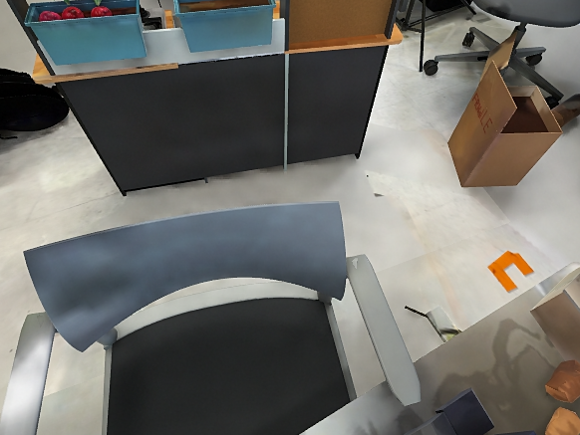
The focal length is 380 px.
farther from lens, the blue planter box at (x=227, y=24) or the point at (x=248, y=268) = blue planter box at (x=227, y=24)
the blue planter box at (x=227, y=24) / the chair at (x=212, y=366) distance (cm) = 86.2
which nearer the point at (x=60, y=168) or the chair at (x=212, y=366) = chair at (x=212, y=366)
farther of the point at (x=4, y=151) and the point at (x=190, y=45) = point at (x=4, y=151)
Distance (the point at (x=267, y=418), the point at (x=248, y=268)) (cm) = 29.2
